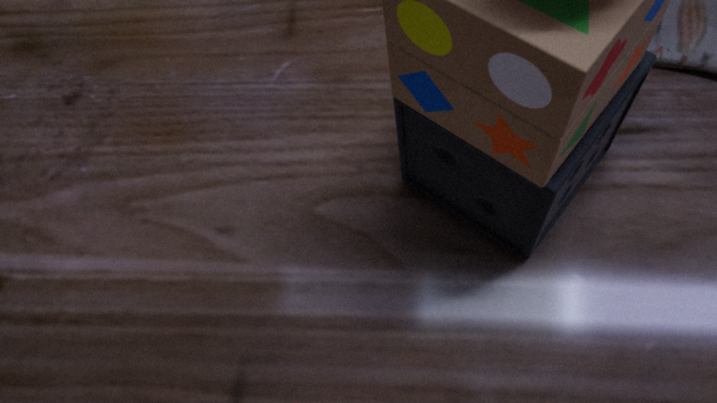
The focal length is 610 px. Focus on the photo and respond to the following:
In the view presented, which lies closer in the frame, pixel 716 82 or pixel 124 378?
pixel 124 378

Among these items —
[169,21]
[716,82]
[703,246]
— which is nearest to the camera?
[703,246]

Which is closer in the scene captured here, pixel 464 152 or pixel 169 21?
pixel 464 152

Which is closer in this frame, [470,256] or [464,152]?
[464,152]

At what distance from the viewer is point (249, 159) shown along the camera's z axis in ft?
0.770

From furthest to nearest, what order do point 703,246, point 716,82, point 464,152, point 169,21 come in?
point 169,21 > point 716,82 > point 703,246 > point 464,152

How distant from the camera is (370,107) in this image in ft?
0.782

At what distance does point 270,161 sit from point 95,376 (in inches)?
3.80

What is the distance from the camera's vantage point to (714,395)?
0.182m

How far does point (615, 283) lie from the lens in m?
0.199

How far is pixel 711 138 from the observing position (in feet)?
0.711

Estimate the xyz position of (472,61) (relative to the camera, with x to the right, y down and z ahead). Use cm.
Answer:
(2.5, -3.1, 13.5)

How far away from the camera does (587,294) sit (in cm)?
19.9

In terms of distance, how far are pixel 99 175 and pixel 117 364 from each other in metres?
0.076

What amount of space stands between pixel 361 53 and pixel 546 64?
0.140m

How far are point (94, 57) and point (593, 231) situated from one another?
8.49 inches

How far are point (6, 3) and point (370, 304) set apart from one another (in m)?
0.226

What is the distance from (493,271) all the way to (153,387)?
0.393ft

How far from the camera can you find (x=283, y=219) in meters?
0.222

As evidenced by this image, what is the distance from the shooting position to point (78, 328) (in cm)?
21.4

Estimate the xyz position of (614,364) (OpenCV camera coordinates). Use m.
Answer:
(0.079, 0.050, 0.189)

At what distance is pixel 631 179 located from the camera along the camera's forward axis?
0.214 m

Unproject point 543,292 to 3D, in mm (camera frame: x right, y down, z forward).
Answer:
(61, 30, 201)
